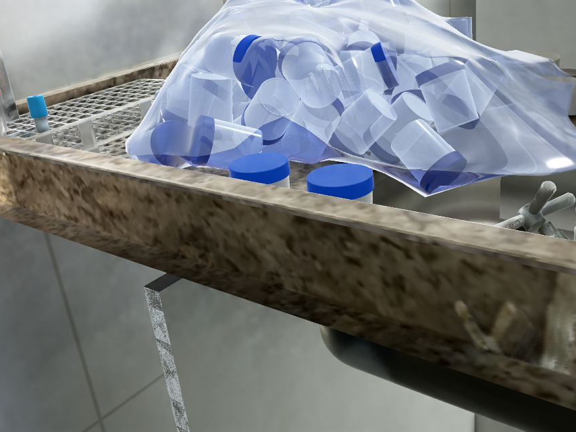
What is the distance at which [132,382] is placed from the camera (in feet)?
3.115

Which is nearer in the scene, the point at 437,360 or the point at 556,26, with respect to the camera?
the point at 437,360

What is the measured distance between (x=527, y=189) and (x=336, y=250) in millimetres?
458

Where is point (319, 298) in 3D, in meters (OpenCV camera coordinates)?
(0.020, 0.052, 0.405)

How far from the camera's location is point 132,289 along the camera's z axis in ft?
3.018

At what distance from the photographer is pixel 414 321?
0.363m

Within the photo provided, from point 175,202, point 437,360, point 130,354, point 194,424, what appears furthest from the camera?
point 130,354

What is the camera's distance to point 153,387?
98.5 centimetres

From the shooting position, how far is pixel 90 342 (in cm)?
88.0

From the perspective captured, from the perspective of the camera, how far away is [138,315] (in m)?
0.937

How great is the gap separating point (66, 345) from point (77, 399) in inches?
3.35

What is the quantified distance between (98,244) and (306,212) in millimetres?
239

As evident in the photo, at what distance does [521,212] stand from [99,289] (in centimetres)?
65.5

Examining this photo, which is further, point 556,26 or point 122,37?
point 556,26

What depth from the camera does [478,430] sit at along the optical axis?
1062mm

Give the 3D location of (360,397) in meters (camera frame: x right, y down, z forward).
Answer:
(0.084, 0.209, 0.747)

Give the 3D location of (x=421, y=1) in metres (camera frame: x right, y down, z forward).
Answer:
(0.288, -0.464, 1.405)

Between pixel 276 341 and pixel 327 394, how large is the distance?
0.125 metres

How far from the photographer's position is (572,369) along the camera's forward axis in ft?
1.021

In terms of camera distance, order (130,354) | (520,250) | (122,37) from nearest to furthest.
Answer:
(520,250)
(122,37)
(130,354)

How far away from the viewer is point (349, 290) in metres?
0.386

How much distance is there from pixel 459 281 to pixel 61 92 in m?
0.584

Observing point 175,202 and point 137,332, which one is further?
point 137,332
